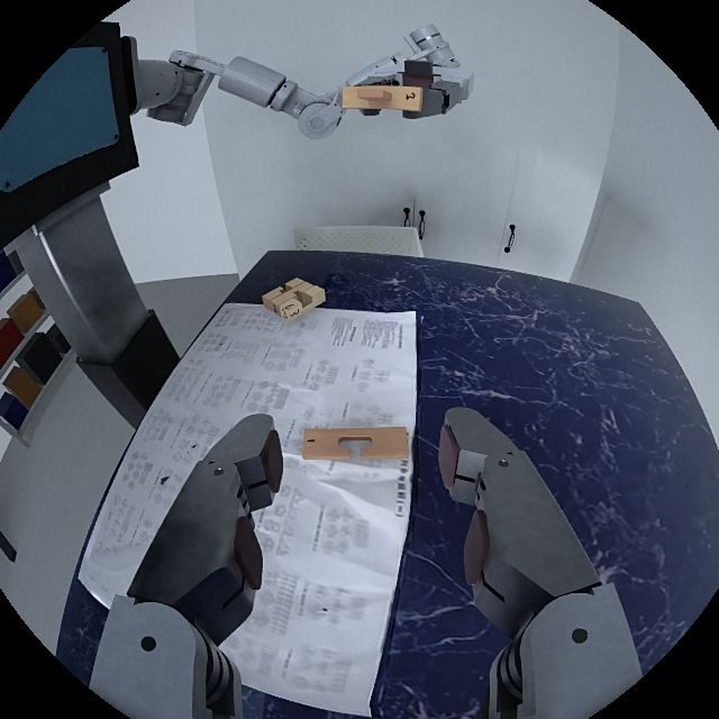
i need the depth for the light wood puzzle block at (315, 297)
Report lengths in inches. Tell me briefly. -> 15.3 inches, roughly.
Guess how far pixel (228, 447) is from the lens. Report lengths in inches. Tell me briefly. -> 5.2 inches from the camera.
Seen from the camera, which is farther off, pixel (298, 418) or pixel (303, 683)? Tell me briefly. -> I think pixel (298, 418).
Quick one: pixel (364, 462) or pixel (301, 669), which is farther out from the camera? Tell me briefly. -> Pixel (364, 462) is farther.
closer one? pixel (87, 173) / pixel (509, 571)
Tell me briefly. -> Pixel (509, 571) is closer.
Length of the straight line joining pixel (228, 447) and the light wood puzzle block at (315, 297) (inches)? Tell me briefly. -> roughly 11.3 inches
